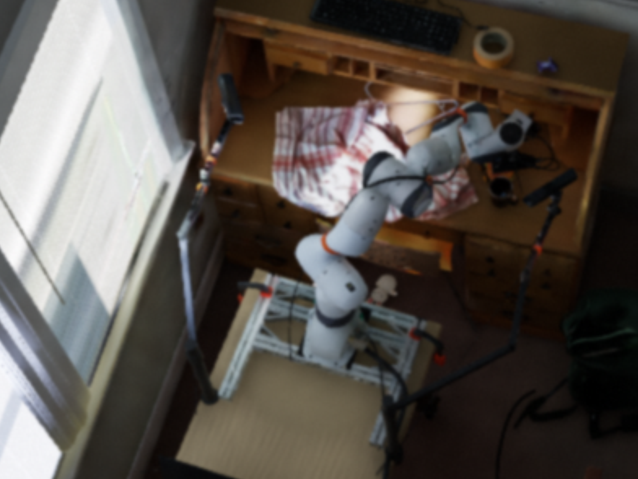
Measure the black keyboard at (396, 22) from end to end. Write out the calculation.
True size ≈ 45.5 cm
Edges: (315, 1), (458, 38)
Size in the image = √((458 − 315)² + (38 − 1)²) = 148 px
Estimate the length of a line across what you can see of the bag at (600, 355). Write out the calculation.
True size ≈ 51.4 cm
Edges: (592, 288), (610, 433)
Size in the image = √((610 − 592)² + (433 − 288)²) = 146 px
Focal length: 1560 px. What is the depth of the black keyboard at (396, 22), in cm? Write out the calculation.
Depth = focal length × true size ÷ size in the image = 1560 × 45.5 ÷ 148 = 479.6 cm
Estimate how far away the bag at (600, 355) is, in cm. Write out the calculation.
Depth = focal length × true size ÷ size in the image = 1560 × 51.4 ÷ 146 = 549.2 cm
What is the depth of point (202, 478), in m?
4.312
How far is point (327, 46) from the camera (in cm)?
477.1
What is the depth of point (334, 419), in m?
4.627
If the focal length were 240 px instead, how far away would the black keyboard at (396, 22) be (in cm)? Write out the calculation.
Depth = focal length × true size ÷ size in the image = 240 × 45.5 ÷ 148 = 73.8 cm
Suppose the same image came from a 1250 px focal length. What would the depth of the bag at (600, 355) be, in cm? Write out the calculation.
Depth = focal length × true size ÷ size in the image = 1250 × 51.4 ÷ 146 = 440.1 cm
